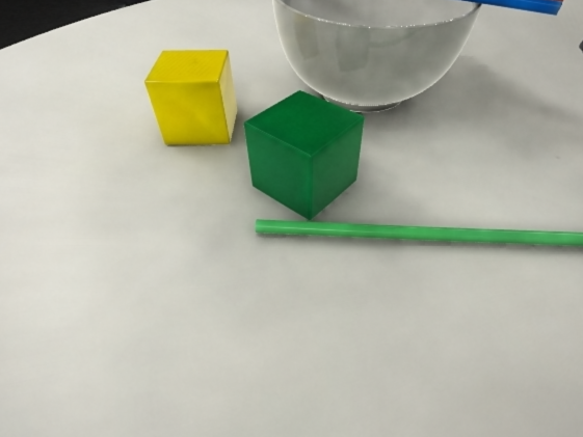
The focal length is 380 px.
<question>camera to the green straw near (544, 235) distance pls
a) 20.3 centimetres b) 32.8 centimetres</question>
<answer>a</answer>
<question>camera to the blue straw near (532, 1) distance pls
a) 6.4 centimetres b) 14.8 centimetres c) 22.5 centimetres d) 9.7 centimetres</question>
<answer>c</answer>
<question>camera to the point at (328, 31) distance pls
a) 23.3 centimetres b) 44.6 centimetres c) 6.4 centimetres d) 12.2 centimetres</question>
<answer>a</answer>
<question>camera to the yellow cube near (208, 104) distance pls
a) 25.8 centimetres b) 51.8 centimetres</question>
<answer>a</answer>
